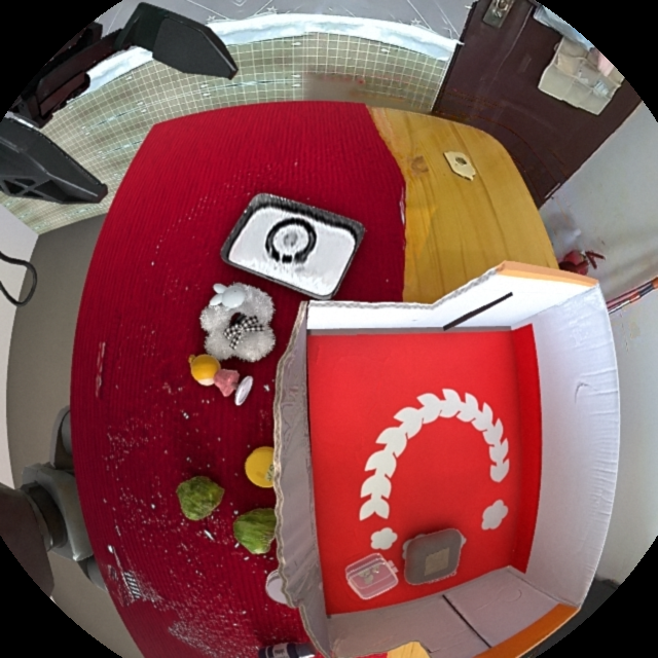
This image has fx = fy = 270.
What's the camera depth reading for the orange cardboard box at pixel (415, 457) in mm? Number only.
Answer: 191
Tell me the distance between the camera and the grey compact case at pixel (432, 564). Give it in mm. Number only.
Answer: 148
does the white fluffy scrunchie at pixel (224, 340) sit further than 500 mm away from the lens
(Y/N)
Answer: N
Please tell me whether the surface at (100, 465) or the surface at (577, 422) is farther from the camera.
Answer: surface at (100, 465)
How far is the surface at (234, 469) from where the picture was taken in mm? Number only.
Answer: 185
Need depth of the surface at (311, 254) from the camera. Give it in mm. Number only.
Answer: 219
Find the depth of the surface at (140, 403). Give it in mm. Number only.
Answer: 191
